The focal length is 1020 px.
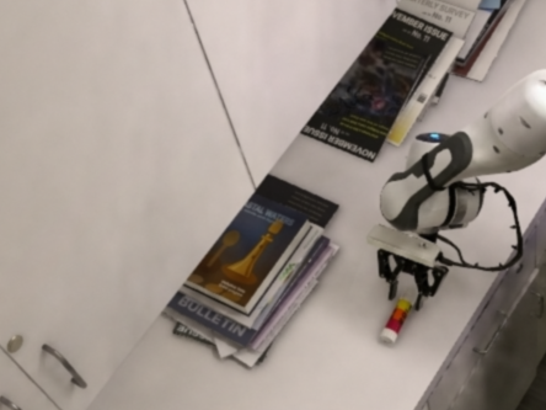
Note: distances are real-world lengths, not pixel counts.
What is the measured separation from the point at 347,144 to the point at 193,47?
3.087ft

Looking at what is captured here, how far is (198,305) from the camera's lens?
205.1 centimetres

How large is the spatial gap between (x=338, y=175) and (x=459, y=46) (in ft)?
1.285

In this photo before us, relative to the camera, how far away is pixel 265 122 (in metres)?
1.569

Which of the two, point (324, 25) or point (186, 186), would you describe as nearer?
point (186, 186)

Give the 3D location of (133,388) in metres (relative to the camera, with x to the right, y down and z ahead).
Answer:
(-0.275, 0.361, 2.014)

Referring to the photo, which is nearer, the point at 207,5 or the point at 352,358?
the point at 207,5

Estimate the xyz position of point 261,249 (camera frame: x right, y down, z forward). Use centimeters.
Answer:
(-2.3, 8.9, 203.7)

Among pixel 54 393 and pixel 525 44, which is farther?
pixel 525 44

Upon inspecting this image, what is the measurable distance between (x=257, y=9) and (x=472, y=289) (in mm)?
817

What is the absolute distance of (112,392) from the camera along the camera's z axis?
2019mm

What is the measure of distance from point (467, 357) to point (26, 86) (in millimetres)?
1216

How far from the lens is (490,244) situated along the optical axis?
2033 millimetres

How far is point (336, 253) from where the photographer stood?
82.48 inches

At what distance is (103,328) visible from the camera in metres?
1.422

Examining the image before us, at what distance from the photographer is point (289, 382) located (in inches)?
76.86

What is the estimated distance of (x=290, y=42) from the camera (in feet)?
5.055

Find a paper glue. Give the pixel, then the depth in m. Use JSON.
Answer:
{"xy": [399, 312], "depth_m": 1.955}
